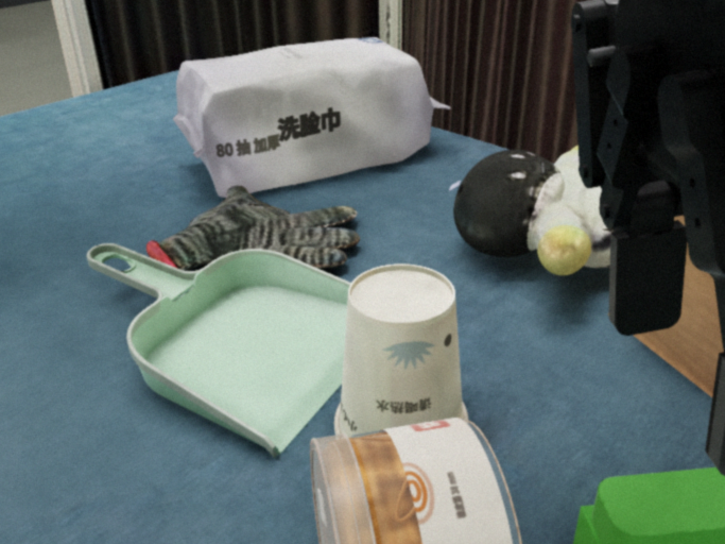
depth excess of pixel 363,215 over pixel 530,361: 16.9 centimetres
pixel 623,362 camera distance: 42.4 centimetres
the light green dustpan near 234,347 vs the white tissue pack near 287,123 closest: the light green dustpan
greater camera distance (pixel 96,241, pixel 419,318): pixel 96,241
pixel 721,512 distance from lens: 26.3 centimetres
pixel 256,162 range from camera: 61.9 centimetres
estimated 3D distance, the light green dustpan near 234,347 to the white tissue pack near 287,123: 24.6 centimetres
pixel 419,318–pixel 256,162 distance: 34.2 centimetres
